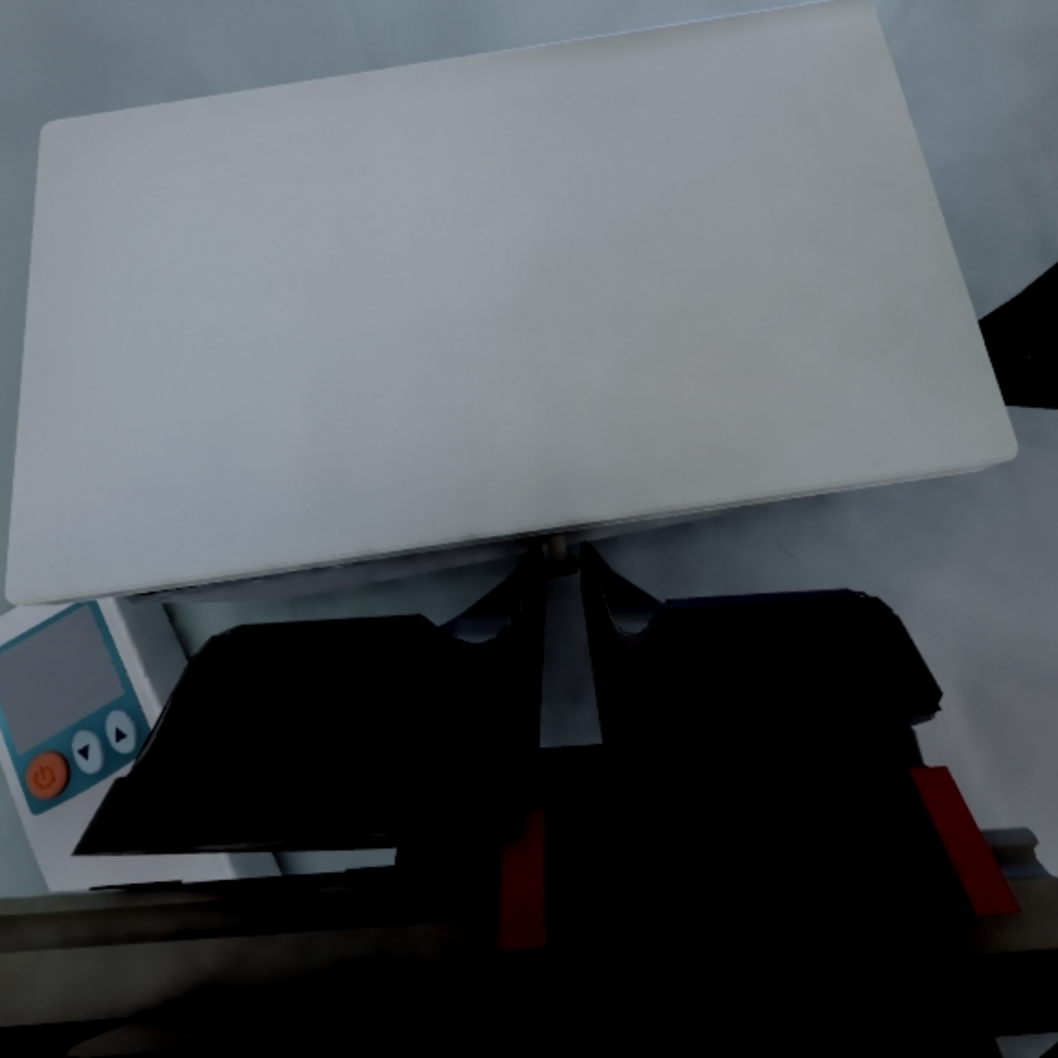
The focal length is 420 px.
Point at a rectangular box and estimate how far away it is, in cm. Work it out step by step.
Location: (393, 303)
Opposite edges: (20, 394), (952, 248)
Size in pixels = √((952 − 20)² + (394 − 248)²) = 943 px
Actual size ≈ 24.4 cm
Distance = focal length × actual size / size in pixels = 420 × 24.4 / 943 = 10.9 cm
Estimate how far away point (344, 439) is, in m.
0.105
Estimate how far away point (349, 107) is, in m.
0.121
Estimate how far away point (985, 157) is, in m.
0.196
